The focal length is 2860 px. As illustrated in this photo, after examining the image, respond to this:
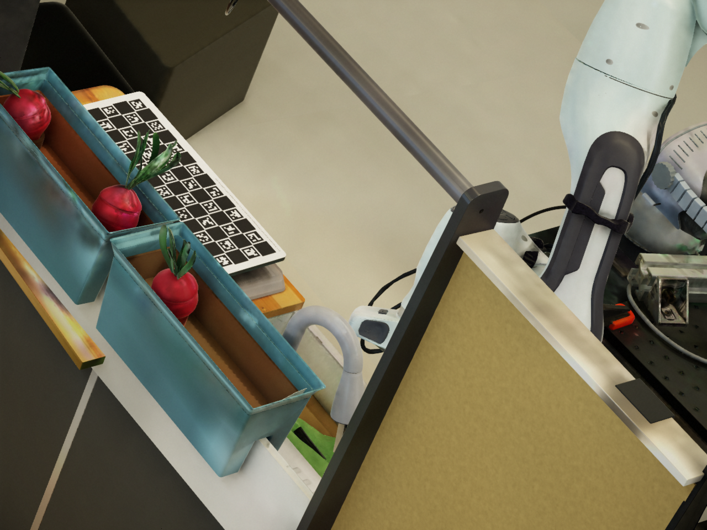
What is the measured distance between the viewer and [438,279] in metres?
2.684

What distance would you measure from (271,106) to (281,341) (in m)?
1.625

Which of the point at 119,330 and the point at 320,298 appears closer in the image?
the point at 119,330

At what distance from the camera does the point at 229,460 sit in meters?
2.906

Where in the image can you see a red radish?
[121,209]

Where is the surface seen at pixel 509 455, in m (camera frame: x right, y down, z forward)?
(0.146, 0.179, 2.684)

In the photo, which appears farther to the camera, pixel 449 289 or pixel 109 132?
pixel 109 132

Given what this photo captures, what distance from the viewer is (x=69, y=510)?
10.481ft

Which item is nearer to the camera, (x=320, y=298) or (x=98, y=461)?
(x=98, y=461)

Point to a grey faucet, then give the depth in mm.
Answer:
(327, 319), 2909 mm

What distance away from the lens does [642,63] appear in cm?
292.0

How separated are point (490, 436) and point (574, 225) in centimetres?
30.2

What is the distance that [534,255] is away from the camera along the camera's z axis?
2.993 m

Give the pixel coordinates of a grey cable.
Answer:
(694, 356)

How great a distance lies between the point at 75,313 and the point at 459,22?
6.284ft

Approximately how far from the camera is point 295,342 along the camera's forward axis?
295.3cm

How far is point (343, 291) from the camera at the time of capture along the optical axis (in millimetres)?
4237

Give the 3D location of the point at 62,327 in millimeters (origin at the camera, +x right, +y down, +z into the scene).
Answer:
(-315, 67, 3091)

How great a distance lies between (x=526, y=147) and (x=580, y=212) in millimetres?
1792

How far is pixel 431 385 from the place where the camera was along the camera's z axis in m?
2.748
